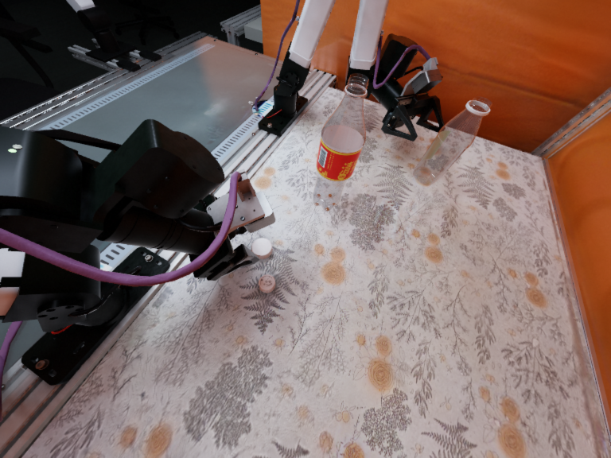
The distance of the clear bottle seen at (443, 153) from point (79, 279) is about twenty-five inches.
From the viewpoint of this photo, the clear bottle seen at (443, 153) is nineteen inches away.
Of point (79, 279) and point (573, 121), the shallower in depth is point (79, 279).
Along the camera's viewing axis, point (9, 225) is six inches out.
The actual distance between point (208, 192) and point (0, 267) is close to eight inches.
